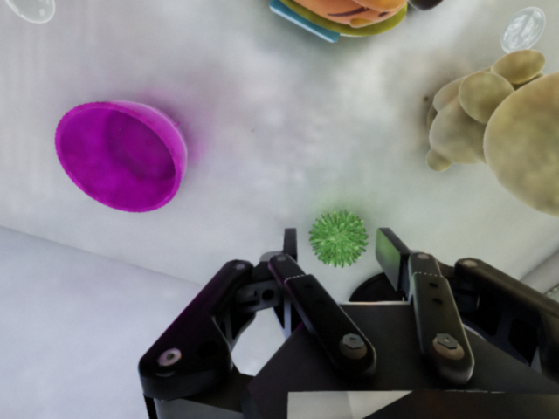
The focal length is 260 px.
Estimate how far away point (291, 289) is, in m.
0.094
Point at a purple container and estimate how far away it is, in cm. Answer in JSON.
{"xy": [99, 151], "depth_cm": 15.2}
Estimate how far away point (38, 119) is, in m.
0.155
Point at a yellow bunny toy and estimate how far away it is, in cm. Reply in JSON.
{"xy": [506, 120], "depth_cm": 8.9}
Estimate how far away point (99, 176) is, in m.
0.151
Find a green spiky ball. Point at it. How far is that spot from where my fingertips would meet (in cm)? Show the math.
Where the fingertips would meet: pixel (336, 241), depth ≈ 17.1 cm
Green spiky ball: pixel (341, 234), depth ≈ 16.7 cm
Forward = object depth - fingertip depth = 16.7 - 17.1 = -0.4 cm
Right of the fingertips ≈ 0.3 cm
Down from the fingertips ≈ -0.4 cm
Straight-line distance = √(forward² + right² + down²) = √((-0.4)² + 0.3² + (-0.4)²) = 0.6 cm
